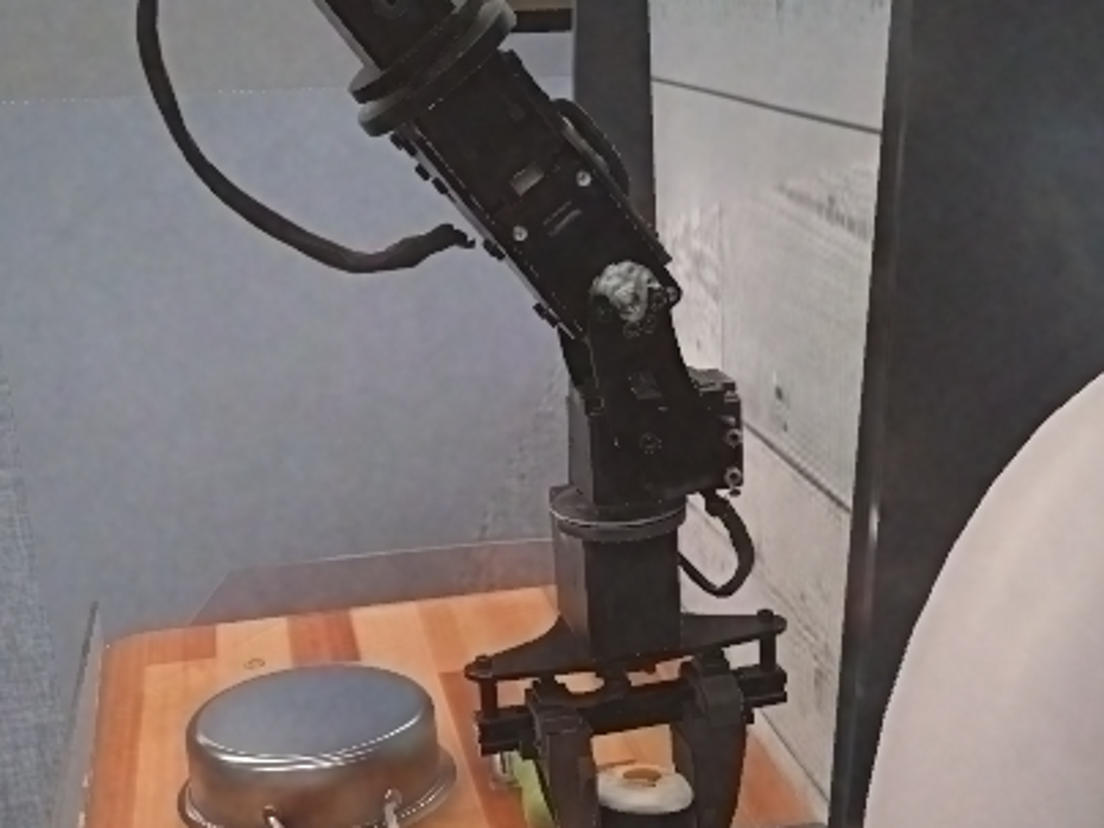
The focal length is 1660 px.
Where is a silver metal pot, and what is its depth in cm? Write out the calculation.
Pixel: (263, 747)
Edges: (186, 753), (456, 769)
Size in pixels = sqrt((456 - 186)^2 + (769 - 753)^2) = 270 px
Actual size: about 9.4 cm
Distance = focal length * actual size / size in pixels = 1660 * 9.4 / 270 = 57.8 cm
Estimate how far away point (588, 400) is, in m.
0.464
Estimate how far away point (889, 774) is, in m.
0.162
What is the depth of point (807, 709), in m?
0.559
